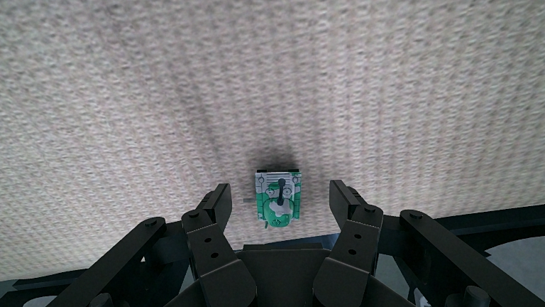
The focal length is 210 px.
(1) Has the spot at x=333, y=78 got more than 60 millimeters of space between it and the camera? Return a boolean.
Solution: True
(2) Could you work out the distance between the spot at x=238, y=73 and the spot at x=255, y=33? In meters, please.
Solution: 0.026 meters.
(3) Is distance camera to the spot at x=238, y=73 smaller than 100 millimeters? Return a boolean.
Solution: False
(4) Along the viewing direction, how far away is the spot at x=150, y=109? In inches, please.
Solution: 5.8 inches.
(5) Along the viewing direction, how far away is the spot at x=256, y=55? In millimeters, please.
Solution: 131 millimeters.
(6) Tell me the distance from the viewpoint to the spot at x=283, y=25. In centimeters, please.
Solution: 12.3 centimeters.
